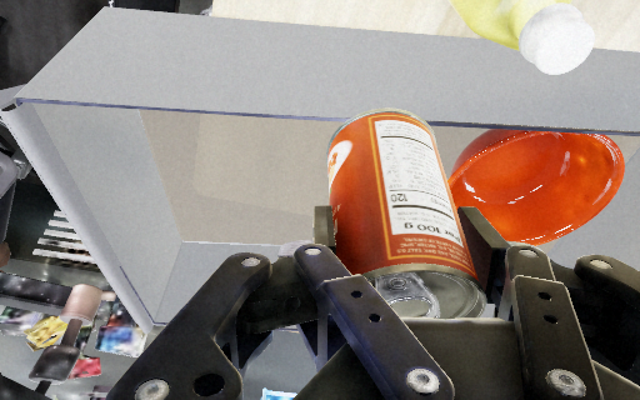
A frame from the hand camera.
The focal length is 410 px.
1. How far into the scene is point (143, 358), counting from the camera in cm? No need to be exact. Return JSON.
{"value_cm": 8}
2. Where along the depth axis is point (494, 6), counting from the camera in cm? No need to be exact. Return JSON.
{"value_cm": 21}
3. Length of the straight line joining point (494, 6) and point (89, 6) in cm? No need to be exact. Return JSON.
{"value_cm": 144}
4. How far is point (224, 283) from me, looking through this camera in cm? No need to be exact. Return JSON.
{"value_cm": 11}
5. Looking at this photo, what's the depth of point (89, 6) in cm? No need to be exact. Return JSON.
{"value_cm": 128}
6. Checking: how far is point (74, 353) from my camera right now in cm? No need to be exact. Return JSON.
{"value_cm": 42}
